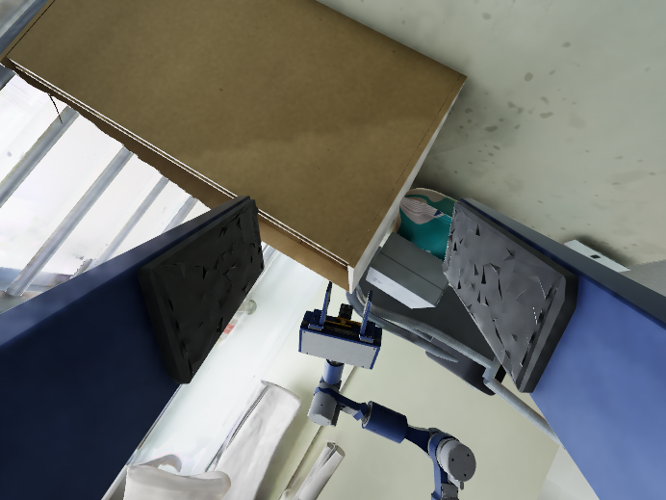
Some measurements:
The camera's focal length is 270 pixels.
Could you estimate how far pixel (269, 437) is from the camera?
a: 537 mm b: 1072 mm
b: 1072 mm
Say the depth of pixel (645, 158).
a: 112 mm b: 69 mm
a: 112 mm
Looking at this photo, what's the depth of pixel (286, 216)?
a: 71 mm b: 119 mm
b: 119 mm
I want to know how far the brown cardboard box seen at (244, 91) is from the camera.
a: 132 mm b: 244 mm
a: 132 mm
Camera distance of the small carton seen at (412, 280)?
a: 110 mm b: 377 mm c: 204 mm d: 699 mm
c: 204 mm
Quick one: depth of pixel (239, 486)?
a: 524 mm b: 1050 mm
b: 1050 mm
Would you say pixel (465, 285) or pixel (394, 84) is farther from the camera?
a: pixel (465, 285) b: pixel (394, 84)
b: pixel (394, 84)
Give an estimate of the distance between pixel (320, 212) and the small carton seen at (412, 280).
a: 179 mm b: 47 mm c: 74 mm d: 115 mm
d: 115 mm
